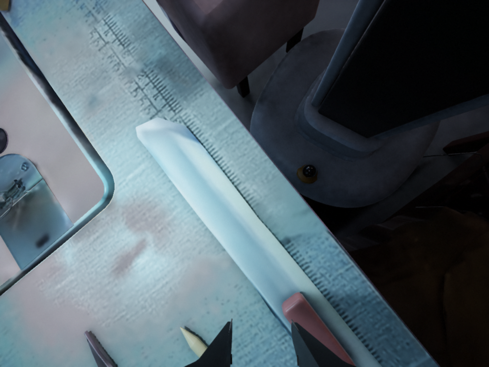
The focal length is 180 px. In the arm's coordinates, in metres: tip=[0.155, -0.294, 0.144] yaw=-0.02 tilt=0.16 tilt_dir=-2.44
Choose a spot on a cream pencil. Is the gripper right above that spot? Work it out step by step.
Cream pencil: at (197, 346)
Going straight down, the gripper lands at: (262, 267)
Offset right in the picture ≈ -0.047 m
Offset up in the picture ≈ -0.057 m
Picture right, in the arm's axes = (cos(yaw), sin(yaw)) = (cos(-0.02), sin(-0.02)) = (1.000, -0.020)
Picture up, in the arm's axes = (-sin(yaw), cos(yaw)) = (0.020, 1.000)
Move = offset right × picture right + offset up × picture up = -0.047 × (1.000, -0.020) + (-0.057) × (0.020, 1.000) = (-0.048, -0.056) m
New position = tip + move = (0.155, -0.294) + (-0.048, -0.056) = (0.107, -0.350) m
Distance to move = √((-0.048)² + (-0.056)²) = 0.074 m
Lined up (within 0.02 m)? 0.074 ≥ 0.02, so no
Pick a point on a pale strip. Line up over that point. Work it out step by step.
Pale strip: at (202, 188)
Going straight down, the gripper lands at: (262, 267)
Offset right in the picture ≈ -0.044 m
Offset up in the picture ≈ 0.056 m
Picture right, in the arm's axes = (cos(yaw), sin(yaw)) = (cos(-0.02), sin(-0.02)) = (1.000, -0.020)
Picture up, in the arm's axes = (-sin(yaw), cos(yaw)) = (0.020, 1.000)
Move = offset right × picture right + offset up × picture up = -0.044 × (1.000, -0.020) + 0.056 × (0.020, 1.000) = (-0.043, 0.057) m
New position = tip + move = (0.155, -0.294) + (-0.043, 0.057) = (0.112, -0.237) m
Distance to move = √((-0.043)² + 0.057²) = 0.071 m
Already lined up (within 0.02 m)? 0.071 ≥ 0.02, so no
